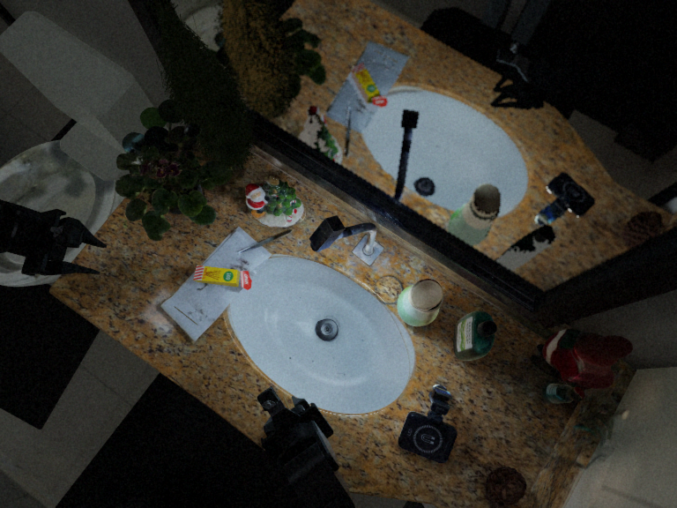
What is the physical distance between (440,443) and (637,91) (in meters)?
0.667

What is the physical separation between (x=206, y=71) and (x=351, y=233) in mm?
321

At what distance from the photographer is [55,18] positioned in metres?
1.173

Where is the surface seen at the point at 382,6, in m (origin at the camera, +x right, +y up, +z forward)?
(0.040, 0.229, 0.451)

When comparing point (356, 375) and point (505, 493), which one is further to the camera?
point (356, 375)

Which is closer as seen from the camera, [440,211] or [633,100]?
[633,100]

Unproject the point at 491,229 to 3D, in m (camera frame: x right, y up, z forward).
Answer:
(0.217, 0.034, 0.693)

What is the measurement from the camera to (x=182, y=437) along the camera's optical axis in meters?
1.360

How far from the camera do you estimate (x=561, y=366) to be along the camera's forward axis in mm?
769

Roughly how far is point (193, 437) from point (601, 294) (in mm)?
1146

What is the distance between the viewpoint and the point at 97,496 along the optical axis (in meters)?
1.321

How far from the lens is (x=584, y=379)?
759mm

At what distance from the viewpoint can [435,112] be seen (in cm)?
54.0

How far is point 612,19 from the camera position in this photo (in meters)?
0.332

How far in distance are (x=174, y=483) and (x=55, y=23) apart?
117.2 centimetres

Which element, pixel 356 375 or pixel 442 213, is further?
pixel 356 375

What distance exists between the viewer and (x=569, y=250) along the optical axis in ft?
2.011
